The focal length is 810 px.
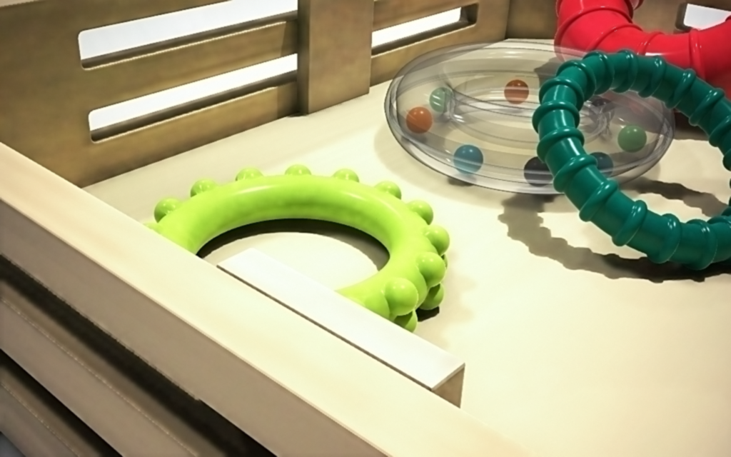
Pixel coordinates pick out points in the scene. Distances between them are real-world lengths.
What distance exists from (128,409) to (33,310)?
0.025 m

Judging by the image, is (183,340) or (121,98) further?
(121,98)

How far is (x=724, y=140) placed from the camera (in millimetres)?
205

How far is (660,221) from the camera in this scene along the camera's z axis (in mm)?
177

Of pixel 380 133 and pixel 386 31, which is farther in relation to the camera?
pixel 386 31

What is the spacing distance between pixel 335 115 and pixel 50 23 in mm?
97

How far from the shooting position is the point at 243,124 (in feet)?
0.816

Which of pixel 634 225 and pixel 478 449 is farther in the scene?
pixel 634 225

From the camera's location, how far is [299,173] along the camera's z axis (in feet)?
0.640

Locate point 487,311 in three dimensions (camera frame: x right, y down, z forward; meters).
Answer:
(0.025, 0.017, 0.167)

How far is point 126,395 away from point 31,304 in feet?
0.084

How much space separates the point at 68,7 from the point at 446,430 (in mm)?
163

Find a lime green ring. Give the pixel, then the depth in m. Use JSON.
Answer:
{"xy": [215, 206], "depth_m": 0.183}

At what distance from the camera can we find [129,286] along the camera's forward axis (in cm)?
8.4

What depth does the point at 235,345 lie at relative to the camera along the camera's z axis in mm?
75

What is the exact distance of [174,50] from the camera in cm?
21.9

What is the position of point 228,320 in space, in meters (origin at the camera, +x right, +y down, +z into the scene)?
(-0.013, 0.009, 0.079)

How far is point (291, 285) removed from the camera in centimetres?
8.4
